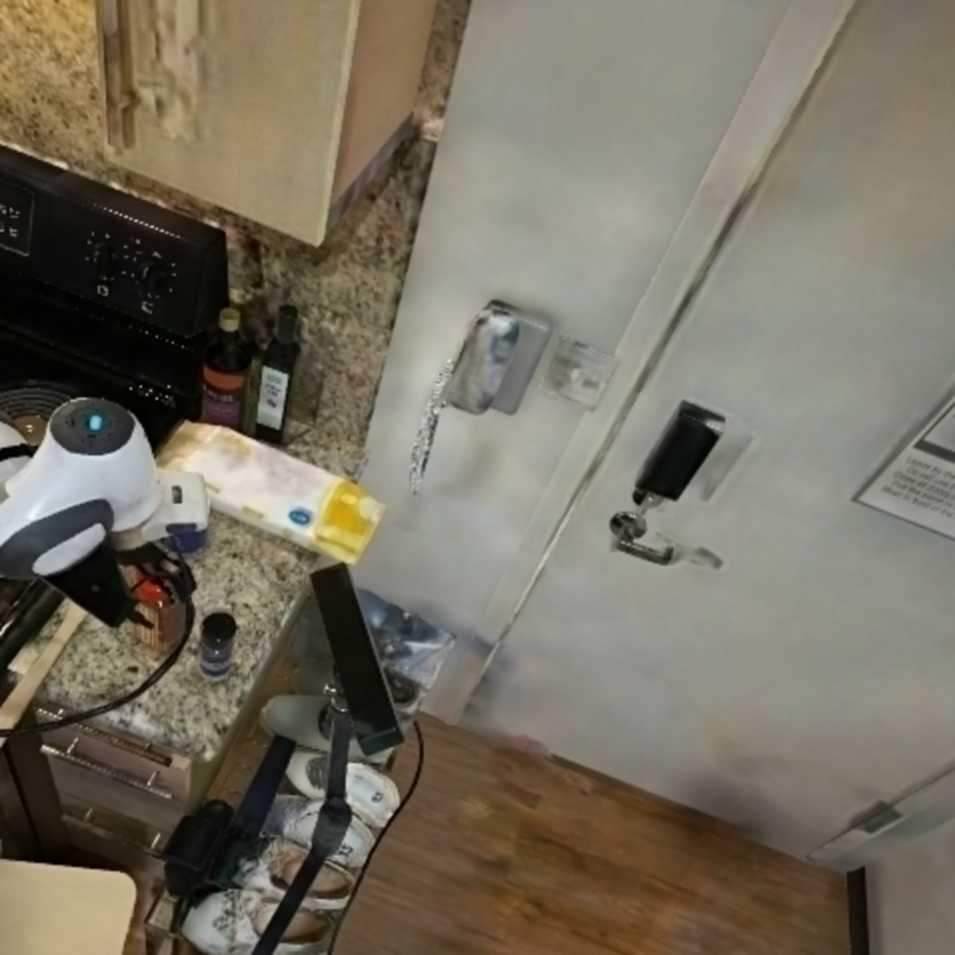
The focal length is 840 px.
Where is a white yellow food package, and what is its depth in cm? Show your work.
Location: (276, 500)
Edges: (165, 445), (371, 534)
Span in the image = √((371 - 165)² + (534 - 445)²) = 224 px
True span ≈ 35.2 cm
Distance = focal length × true span / span in the image = 840 × 35.2 / 224 = 132.0 cm
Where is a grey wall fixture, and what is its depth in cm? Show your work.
Location: (486, 372)
Edges: (476, 415), (519, 308)
Span in the image = √((519 - 476)² + (415 - 308)²) = 115 px
True span ≈ 18.0 cm
Distance = focal length × true span / span in the image = 840 × 18.0 / 115 = 131.5 cm
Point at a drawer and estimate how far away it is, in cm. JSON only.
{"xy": [118, 832], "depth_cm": 150.6}
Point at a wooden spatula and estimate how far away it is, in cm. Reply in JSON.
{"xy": [56, 642], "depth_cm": 111.4}
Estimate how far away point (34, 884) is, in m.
0.959
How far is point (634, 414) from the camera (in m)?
1.299
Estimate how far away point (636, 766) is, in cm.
201.2
